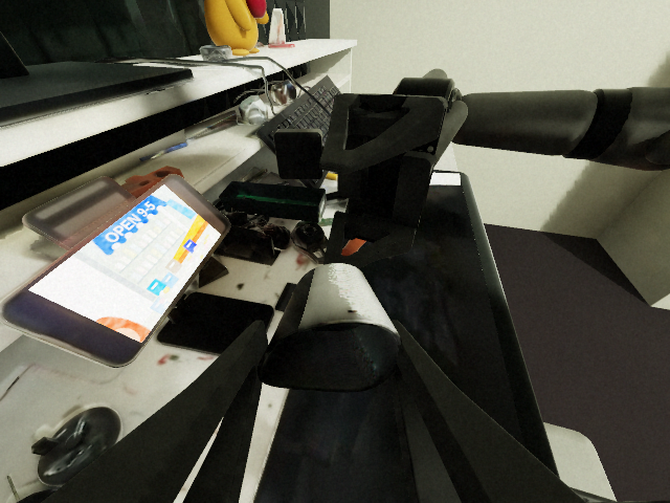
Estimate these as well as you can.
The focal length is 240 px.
Could you tell me how far apart the phone playing cartoon near <132, 288> and the black monitor near <75, 87> really are in centimeters?
about 15 cm

Measure the black mechanical component near <307, 241> to the black case near <274, 205>, straight line. Give it in centimeters.
about 10 cm

Tell me: the black case near <274, 205> or the spot at <667, 208>, which is nearer the camera?
the black case near <274, 205>

